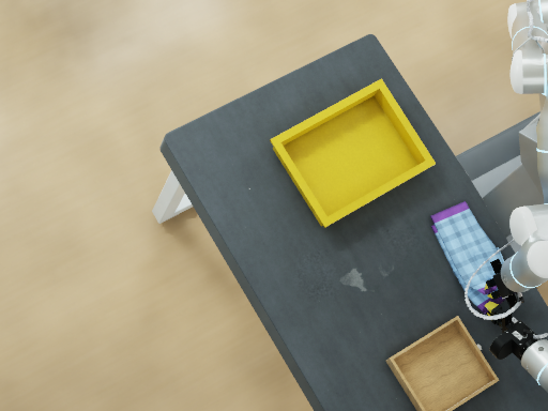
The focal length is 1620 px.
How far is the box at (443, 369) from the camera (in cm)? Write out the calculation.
True size ≈ 25.4 cm
Edge pixels: (405, 393), (480, 346)
Size in pixels = √((480 - 405)² + (393 - 346)²) = 89 px
Depth = focal length · true size / size in pixels = 1620 · 25.4 / 89 = 462.3 cm
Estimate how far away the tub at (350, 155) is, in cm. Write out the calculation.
True size ≈ 28.6 cm
Edge pixels: (326, 108), (377, 196)
Size in pixels = √((377 - 326)² + (196 - 108)²) = 102 px
Depth = focal length · true size / size in pixels = 1620 · 28.6 / 102 = 454.2 cm
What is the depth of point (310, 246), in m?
4.477
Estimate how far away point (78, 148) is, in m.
5.215
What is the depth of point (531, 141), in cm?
472.6
